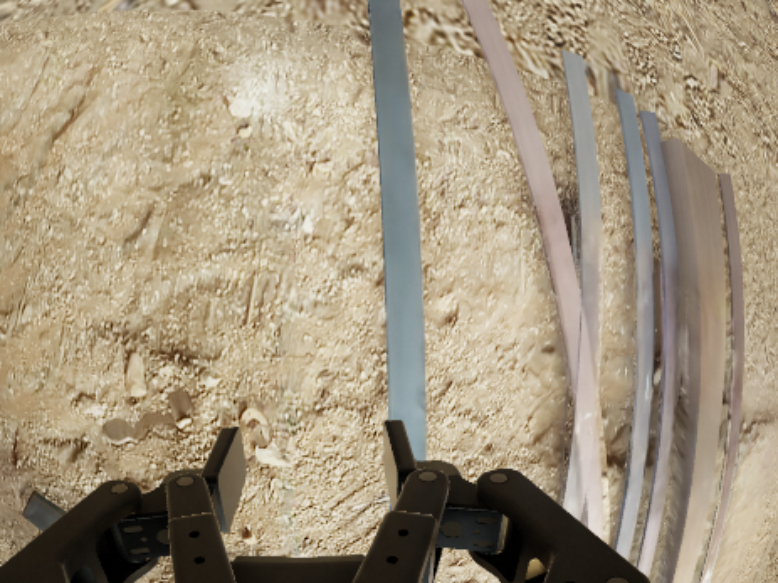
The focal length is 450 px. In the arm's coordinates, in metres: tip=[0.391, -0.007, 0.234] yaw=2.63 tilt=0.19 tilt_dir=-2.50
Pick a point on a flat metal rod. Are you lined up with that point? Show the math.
Flat metal rod: pixel (588, 348)
Spot straight below the gripper: (305, 367)
Error right in the picture ≈ 0.259 m
Error up in the picture ≈ 0.001 m
Picture right, in the arm's axes = (cos(yaw), sin(yaw)) = (cos(2.63), sin(2.63)) = (-0.872, 0.490)
Picture up, in the arm's axes = (-sin(yaw), cos(yaw)) = (-0.490, -0.872)
Move = error right × picture right + error up × picture up = 0.259 × (-0.872, 0.490) + 0.001 × (-0.490, -0.872) = (-0.226, 0.126) m
Goal = tip + move = (0.391, -0.007) + (-0.226, 0.126) = (0.165, 0.119) m
Distance to move = √((-0.226)² + 0.126²) = 0.259 m
Lined up (within 0.02 m)? 0.259 ≥ 0.02, so no
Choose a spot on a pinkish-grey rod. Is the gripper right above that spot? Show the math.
Pinkish-grey rod: pixel (553, 232)
Spot straight below the gripper: (305, 367)
Error right in the picture ≈ 0.227 m
Error up in the picture ≈ 0.108 m
Picture right, in the arm's axes = (cos(yaw), sin(yaw)) = (cos(2.63), sin(2.63)) = (-0.872, 0.490)
Picture up, in the arm's axes = (-sin(yaw), cos(yaw)) = (-0.490, -0.872)
Move = error right × picture right + error up × picture up = 0.227 × (-0.872, 0.490) + 0.108 × (-0.490, -0.872) = (-0.251, 0.017) m
Goal = tip + move = (0.391, -0.007) + (-0.251, 0.017) = (0.140, 0.010) m
Distance to move = √((-0.251)² + 0.017²) = 0.252 m
Lined up (within 0.02 m)? 0.252 ≥ 0.02, so no
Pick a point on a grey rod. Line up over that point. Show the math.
Grey rod: pixel (639, 422)
Spot straight below the gripper: (305, 367)
Error right in the picture ≈ 0.331 m
Error up in the picture ≈ -0.083 m
Picture right, in the arm's axes = (cos(yaw), sin(yaw)) = (cos(2.63), sin(2.63)) = (-0.872, 0.490)
Picture up, in the arm's axes = (-sin(yaw), cos(yaw)) = (-0.490, -0.872)
Move = error right × picture right + error up × picture up = 0.331 × (-0.872, 0.490) + (-0.083) × (-0.490, -0.872) = (-0.248, 0.235) m
Goal = tip + move = (0.391, -0.007) + (-0.248, 0.235) = (0.143, 0.228) m
Distance to move = √((-0.248)² + 0.235²) = 0.342 m
Lined up to begin with (within 0.02 m)? 0.342 ≥ 0.02, so no
